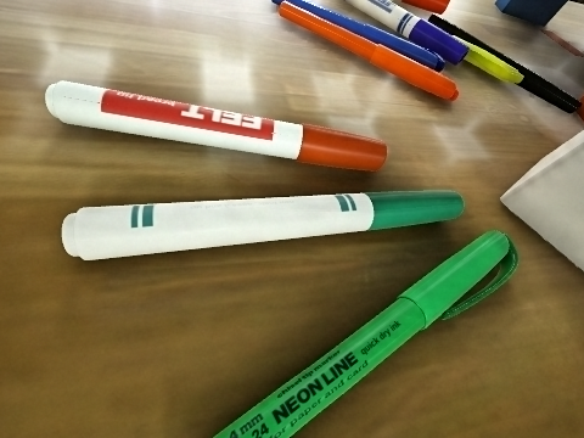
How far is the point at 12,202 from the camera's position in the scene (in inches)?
3.03

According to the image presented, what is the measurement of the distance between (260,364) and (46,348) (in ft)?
0.17

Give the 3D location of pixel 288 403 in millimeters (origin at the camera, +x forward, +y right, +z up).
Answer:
(60, -1, -42)

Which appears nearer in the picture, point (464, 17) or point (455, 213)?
point (455, 213)

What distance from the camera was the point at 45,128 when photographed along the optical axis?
0.09m

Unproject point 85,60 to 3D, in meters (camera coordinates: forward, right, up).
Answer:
(0.120, -0.099, 0.075)

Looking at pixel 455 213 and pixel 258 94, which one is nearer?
pixel 455 213

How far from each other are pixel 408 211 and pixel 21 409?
0.12m

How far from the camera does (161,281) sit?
3.00 inches

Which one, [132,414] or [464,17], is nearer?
[132,414]

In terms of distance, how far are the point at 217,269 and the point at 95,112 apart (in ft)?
0.23

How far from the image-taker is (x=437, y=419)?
0.08m

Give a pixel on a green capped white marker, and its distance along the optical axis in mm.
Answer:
(138, 235), 69 mm

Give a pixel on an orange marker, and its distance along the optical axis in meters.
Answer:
(366,49), 0.179 meters

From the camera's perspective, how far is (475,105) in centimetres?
19.0

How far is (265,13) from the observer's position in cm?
19.3

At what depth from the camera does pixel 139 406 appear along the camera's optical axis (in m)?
0.06

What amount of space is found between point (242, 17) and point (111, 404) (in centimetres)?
21.9

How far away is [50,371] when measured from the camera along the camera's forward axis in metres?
0.06

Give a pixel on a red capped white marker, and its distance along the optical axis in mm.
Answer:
(264,133), 102 mm
